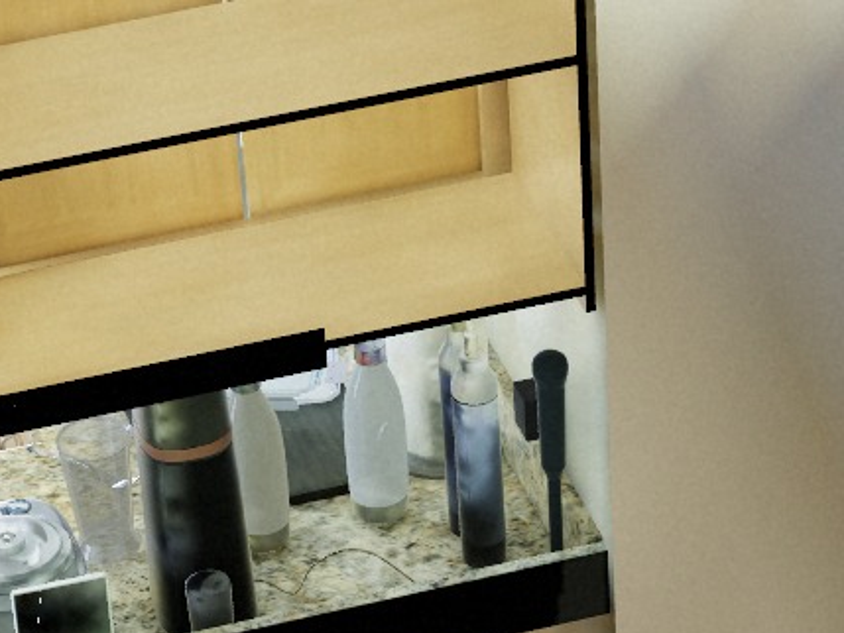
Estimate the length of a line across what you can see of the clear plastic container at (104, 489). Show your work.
Real size: about 8.4 cm
Opposite edges: (69, 492), (131, 487)
Size in pixels = sqrt((131 - 69)^2 + (492 - 487)^2) = 62 px
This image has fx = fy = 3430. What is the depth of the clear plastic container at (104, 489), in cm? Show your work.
Distance = focal length * real size / size in pixels = 3430 * 8.4 / 62 = 464.7 cm
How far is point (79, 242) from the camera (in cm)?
437.5
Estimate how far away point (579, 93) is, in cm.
405.6
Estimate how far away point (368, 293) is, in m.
4.237
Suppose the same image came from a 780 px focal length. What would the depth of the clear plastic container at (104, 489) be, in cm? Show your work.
Distance = focal length * real size / size in pixels = 780 * 8.4 / 62 = 105.7 cm
